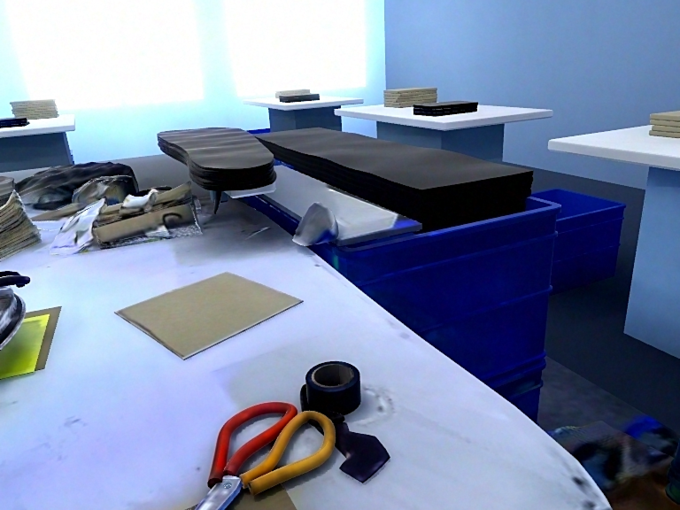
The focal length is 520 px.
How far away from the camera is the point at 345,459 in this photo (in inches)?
17.83

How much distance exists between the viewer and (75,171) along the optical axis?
154.8cm

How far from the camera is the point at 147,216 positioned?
1071 millimetres

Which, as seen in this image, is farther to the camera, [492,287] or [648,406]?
[648,406]

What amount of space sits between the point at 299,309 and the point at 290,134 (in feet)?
4.793

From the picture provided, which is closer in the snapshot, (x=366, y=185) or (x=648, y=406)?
(x=366, y=185)

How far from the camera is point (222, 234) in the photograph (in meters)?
1.101

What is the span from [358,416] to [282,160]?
1.396 m

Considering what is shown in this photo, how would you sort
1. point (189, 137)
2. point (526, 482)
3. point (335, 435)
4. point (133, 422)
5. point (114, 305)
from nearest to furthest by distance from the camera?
point (526, 482)
point (335, 435)
point (133, 422)
point (114, 305)
point (189, 137)

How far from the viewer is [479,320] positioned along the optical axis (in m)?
1.138

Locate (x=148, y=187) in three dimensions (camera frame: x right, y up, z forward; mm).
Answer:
(-657, 232, 1782)

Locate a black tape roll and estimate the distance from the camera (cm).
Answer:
(336, 389), 50.5 cm

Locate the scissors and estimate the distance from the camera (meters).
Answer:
[256, 482], 0.419 meters

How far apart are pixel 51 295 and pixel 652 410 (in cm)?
175.9

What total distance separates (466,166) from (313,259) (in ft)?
1.866

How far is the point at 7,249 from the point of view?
1030mm

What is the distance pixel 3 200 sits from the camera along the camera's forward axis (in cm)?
139.9

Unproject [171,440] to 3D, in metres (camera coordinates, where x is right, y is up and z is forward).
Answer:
(-0.160, -0.176, 0.492)

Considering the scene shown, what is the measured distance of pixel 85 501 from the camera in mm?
427
